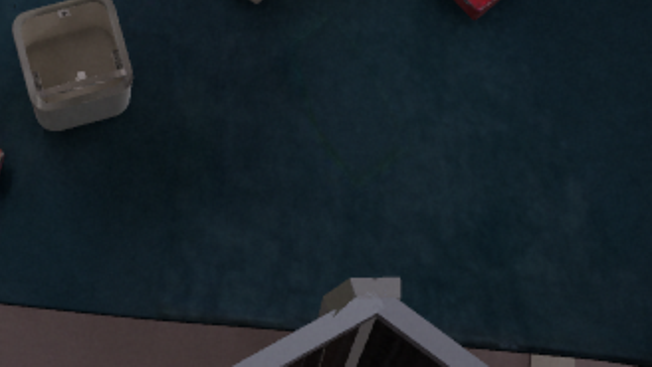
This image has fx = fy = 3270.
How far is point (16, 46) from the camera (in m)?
4.327
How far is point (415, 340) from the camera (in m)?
3.341
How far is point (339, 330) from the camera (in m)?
3.344
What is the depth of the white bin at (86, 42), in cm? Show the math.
Actual size ≈ 14.0 cm
Opposite edges: (23, 76), (126, 48)
Size in the image = √((126 − 23)² + (76 − 48)²) = 107 px
Distance = focal length × actual size / size in the image = 3270 × 14.0 / 107 = 427.9 cm
